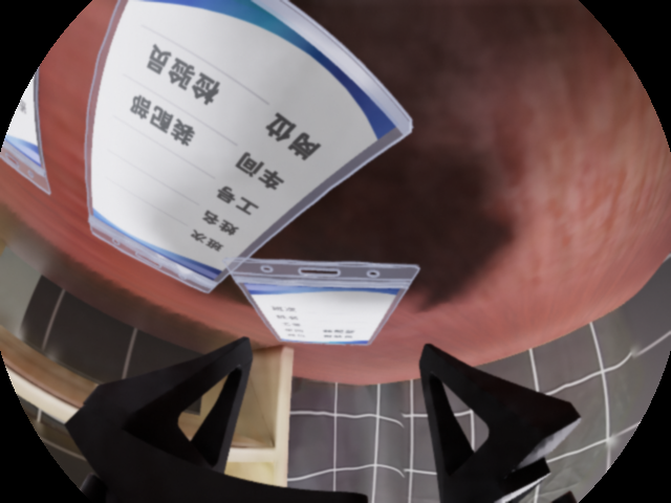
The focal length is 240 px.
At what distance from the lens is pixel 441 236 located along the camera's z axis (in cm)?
7.5

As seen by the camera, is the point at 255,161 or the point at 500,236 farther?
the point at 500,236

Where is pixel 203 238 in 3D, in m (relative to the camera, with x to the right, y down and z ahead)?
(-0.046, -0.005, 0.075)

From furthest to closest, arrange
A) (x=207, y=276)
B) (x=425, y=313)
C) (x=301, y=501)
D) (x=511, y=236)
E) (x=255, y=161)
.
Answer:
(x=425, y=313) → (x=207, y=276) → (x=511, y=236) → (x=255, y=161) → (x=301, y=501)

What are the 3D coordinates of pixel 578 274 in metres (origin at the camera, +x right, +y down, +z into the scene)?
(0.152, 0.014, 0.096)

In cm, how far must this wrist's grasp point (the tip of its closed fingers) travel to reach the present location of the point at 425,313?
5.7

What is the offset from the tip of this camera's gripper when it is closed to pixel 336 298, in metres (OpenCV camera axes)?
(0.000, -0.028, -0.004)

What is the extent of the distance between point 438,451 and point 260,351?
0.180 meters

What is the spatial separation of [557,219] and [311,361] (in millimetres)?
255

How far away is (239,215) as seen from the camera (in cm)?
6.6

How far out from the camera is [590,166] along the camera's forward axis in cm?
4.2

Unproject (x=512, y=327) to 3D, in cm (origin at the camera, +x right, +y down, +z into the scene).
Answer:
(15.9, 6.8, 16.9)

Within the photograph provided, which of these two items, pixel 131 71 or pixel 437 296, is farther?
pixel 437 296

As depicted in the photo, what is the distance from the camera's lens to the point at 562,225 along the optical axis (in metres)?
0.065

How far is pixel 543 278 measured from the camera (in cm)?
9.8

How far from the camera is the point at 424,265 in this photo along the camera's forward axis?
8.9cm

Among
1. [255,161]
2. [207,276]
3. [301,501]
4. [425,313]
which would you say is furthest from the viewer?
[425,313]

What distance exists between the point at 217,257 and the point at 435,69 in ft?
0.293

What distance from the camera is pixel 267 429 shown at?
152 mm

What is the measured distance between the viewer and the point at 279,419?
0.503ft

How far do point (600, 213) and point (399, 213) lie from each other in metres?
0.094

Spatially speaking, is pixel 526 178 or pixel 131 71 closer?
pixel 131 71

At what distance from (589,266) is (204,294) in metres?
0.232

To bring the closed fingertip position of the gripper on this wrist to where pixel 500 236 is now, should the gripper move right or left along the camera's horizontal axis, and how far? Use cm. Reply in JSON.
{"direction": "right", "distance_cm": 5.9}

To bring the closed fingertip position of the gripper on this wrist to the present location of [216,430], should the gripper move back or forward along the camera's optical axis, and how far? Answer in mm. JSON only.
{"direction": "back", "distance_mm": 36}

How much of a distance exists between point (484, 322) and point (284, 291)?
14.5 cm

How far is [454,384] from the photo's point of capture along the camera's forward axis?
0.231 feet
